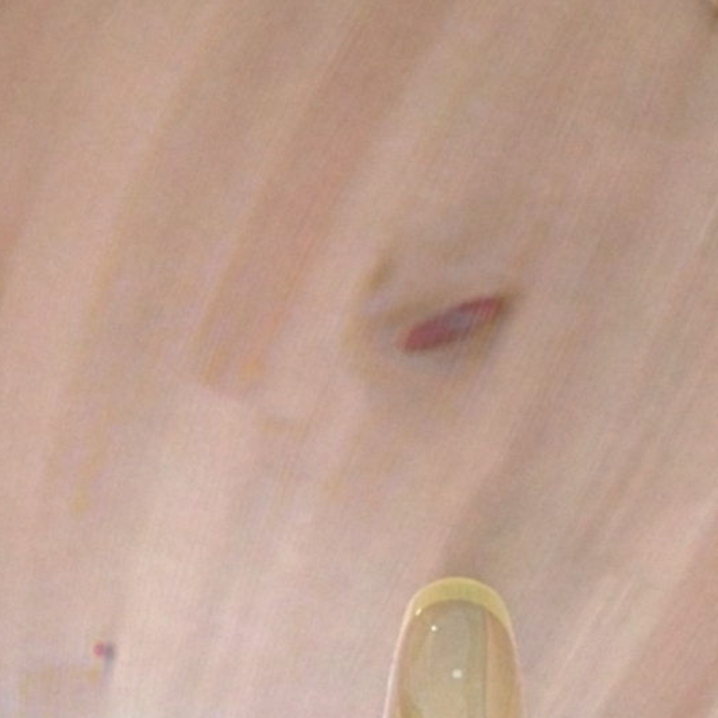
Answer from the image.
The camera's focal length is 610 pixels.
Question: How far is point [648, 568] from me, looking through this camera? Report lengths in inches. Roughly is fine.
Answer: ~7 inches.

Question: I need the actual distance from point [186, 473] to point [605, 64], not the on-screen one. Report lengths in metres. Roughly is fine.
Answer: ~0.20 metres.

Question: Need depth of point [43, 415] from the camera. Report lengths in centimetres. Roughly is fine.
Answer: ~22 centimetres.

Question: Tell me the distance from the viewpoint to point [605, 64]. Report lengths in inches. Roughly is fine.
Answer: ~7 inches.

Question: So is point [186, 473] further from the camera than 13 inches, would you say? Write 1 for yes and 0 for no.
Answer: 0

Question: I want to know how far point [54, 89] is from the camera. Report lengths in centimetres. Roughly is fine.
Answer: ~22 centimetres.

